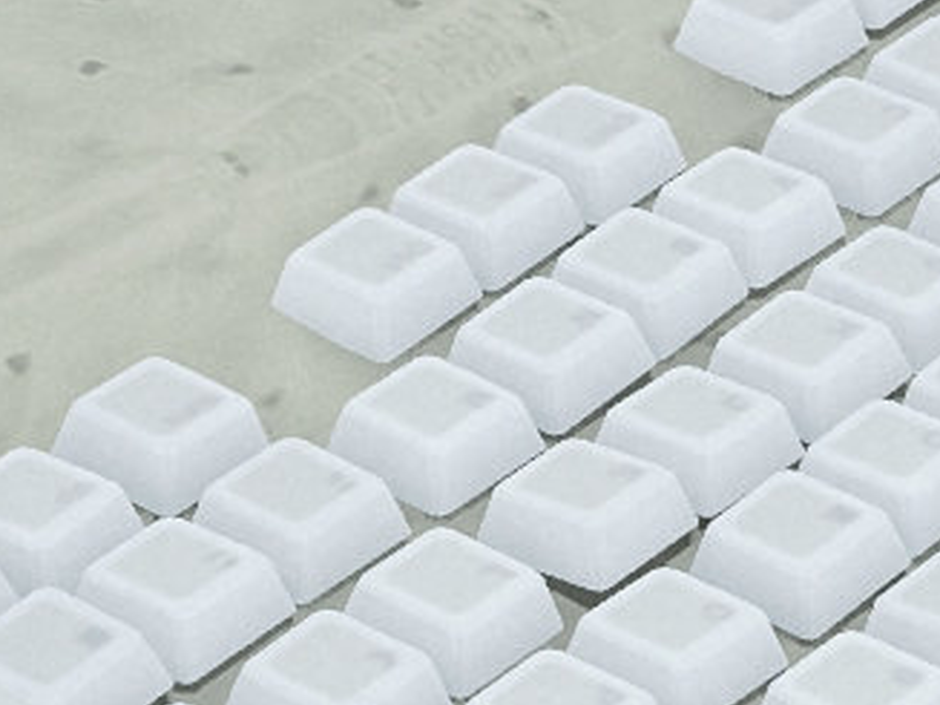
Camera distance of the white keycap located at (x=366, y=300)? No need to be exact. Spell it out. fifty-six centimetres
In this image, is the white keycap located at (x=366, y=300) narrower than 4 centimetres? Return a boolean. true
